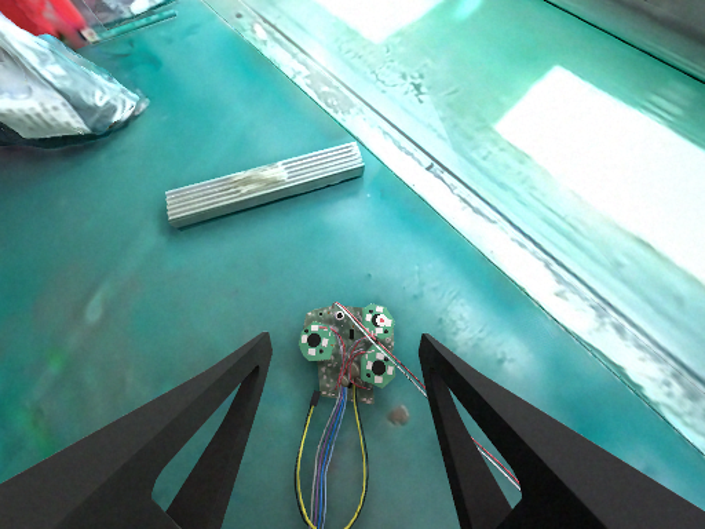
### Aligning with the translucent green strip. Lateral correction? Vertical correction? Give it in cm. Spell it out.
left twenty-three centimetres; up twenty centimetres

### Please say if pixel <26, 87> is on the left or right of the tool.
left

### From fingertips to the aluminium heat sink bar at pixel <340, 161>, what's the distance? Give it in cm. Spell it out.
thirteen centimetres

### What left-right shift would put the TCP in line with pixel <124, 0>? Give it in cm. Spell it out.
left twenty-four centimetres

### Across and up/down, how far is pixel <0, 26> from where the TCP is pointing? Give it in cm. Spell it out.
left twenty-one centimetres; up fifteen centimetres

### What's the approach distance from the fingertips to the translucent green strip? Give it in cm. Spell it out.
twenty-two centimetres

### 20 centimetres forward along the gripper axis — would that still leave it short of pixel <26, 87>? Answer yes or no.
no

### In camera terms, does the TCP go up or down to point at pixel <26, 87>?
up

